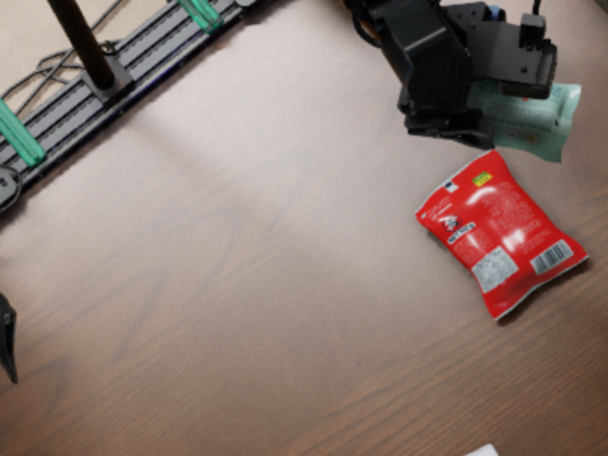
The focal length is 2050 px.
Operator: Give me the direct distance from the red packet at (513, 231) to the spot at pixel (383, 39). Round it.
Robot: roughly 0.4 metres
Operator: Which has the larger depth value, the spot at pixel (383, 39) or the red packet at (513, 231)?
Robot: the red packet at (513, 231)
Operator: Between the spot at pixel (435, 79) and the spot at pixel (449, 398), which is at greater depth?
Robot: the spot at pixel (449, 398)
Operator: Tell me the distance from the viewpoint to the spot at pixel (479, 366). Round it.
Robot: roughly 2.0 metres
